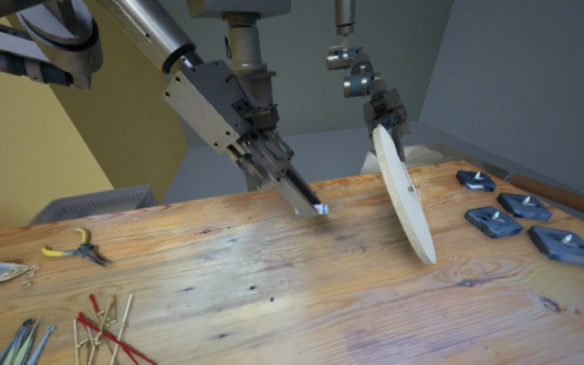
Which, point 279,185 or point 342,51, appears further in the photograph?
point 342,51

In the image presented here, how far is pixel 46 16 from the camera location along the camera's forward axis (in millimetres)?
238

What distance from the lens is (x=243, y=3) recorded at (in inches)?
22.95

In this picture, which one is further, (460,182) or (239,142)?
(460,182)

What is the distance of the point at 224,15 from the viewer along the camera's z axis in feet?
2.069

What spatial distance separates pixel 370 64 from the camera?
27.00 inches

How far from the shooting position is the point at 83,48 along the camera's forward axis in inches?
10.88

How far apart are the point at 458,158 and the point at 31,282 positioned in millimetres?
1263

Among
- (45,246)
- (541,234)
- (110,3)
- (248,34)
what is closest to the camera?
(110,3)

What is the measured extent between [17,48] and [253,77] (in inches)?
19.64

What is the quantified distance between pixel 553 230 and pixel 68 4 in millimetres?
740

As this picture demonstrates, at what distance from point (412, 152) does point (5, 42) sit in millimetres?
1197

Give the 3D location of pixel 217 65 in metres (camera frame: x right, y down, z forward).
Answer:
(-0.087, -0.137, 0.244)

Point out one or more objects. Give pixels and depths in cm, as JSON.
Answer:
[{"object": "dark clock mechanism", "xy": [564, 251], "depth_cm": 32.1}, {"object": "yellow handled pliers", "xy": [89, 250], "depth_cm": 36.9}]

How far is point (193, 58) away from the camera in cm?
22.0

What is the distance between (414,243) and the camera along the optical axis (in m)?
0.231

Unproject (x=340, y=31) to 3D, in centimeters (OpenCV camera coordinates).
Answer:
(18.4, -57.0, 79.0)

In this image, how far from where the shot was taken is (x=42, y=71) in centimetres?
36.4
